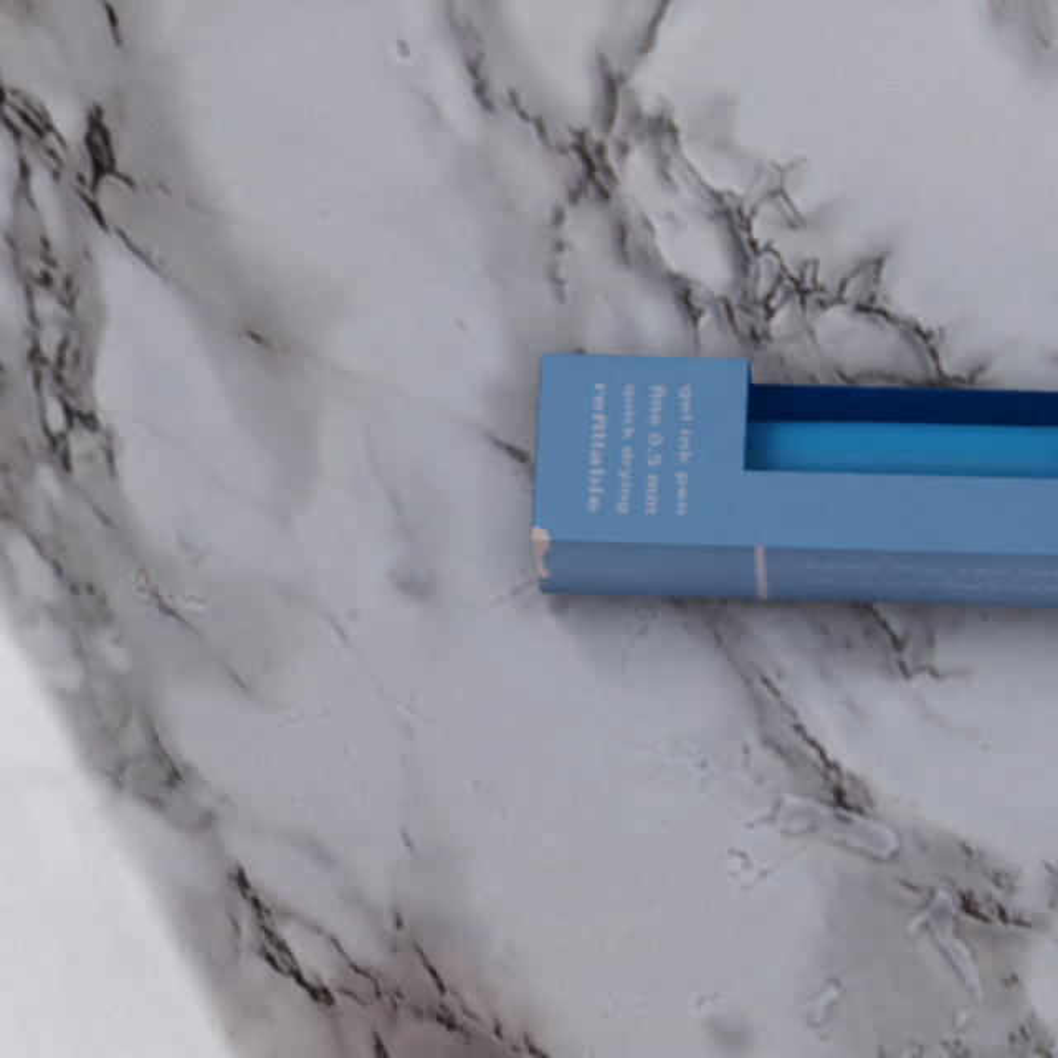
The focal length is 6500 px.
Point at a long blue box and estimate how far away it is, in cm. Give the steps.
Position in the image: (642, 453)
Endpoints: (995, 606), (1001, 390)
Apparent size = sqrt((1001 - 995)^2 + (606 - 390)^2) = 216 px
Real size ≈ 3.9 cm
Depth = focal length * real size / apparent size = 6500 * 3.9 / 216 = 117.4 cm
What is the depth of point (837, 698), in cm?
117.4
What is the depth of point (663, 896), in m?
1.163
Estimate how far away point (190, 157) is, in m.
1.211
